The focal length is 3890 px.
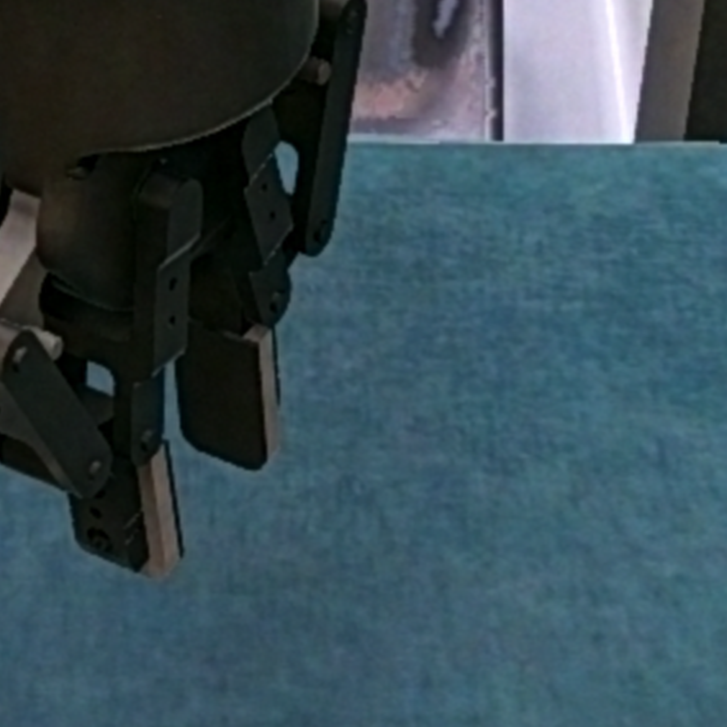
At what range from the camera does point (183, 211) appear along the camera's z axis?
76.1cm

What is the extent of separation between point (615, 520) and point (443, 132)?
1.164ft

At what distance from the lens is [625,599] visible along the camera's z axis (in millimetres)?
1071

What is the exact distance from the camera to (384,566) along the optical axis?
3.527ft

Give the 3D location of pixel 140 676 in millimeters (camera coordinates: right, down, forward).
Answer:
(-60, 84, 1044)

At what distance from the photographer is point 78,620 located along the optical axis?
105.6 centimetres

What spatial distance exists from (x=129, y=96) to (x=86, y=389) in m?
0.096

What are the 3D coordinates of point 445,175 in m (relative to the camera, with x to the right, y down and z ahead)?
(0.025, -0.057, 1.183)

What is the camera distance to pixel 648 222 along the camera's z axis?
1173 millimetres

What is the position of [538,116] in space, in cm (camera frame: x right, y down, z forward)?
(7.7, -10.9, 172.3)

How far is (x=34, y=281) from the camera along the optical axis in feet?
2.461

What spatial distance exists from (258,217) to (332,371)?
33.2cm

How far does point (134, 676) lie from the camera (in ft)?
3.425

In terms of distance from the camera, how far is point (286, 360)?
1.127m

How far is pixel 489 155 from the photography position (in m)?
1.190
